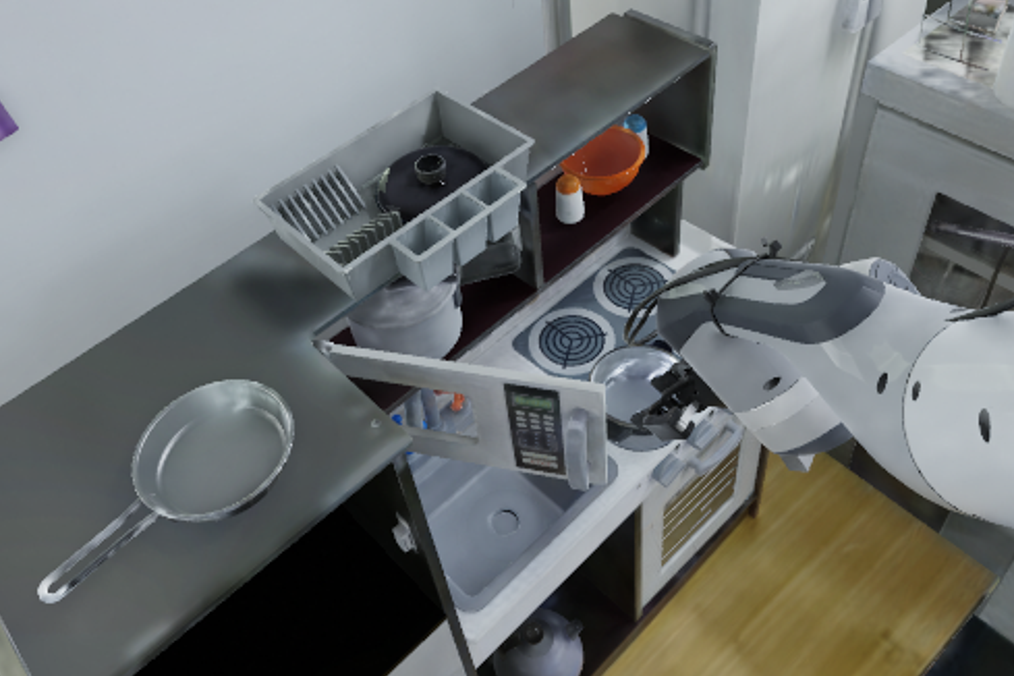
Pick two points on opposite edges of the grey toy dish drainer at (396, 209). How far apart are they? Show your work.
Physical size ≈ 24.1 cm
Edges: (310, 263), (522, 133)
Apparent size = √((522 - 310)² + (263 - 133)²) = 249 px
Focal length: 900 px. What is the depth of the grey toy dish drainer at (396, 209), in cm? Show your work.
Depth = focal length × physical size / apparent size = 900 × 24.1 / 249 = 87.1 cm
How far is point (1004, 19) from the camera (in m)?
1.304
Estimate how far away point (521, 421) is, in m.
0.795
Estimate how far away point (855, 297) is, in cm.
53.0
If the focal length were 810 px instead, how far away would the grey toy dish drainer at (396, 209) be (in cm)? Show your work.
Depth = focal length × physical size / apparent size = 810 × 24.1 / 249 = 78.4 cm
